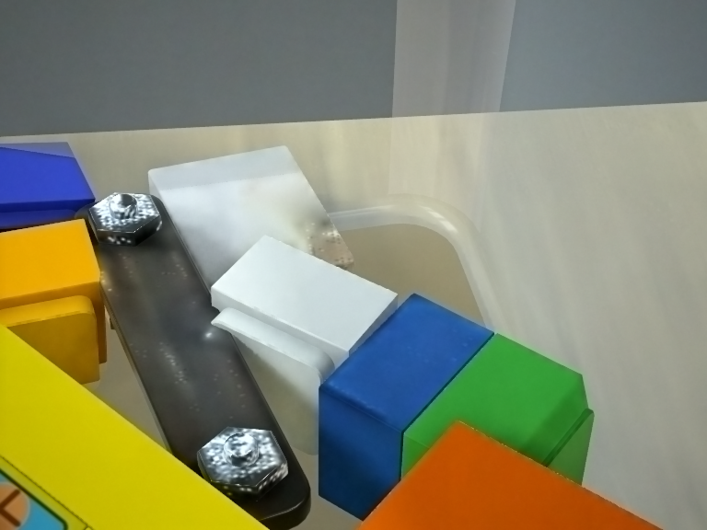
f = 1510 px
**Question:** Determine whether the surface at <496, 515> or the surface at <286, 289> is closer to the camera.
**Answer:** The surface at <496, 515>

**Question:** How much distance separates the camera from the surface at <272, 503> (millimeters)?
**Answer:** 258 millimetres

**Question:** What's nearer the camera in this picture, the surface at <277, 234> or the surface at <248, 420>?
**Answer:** The surface at <248, 420>

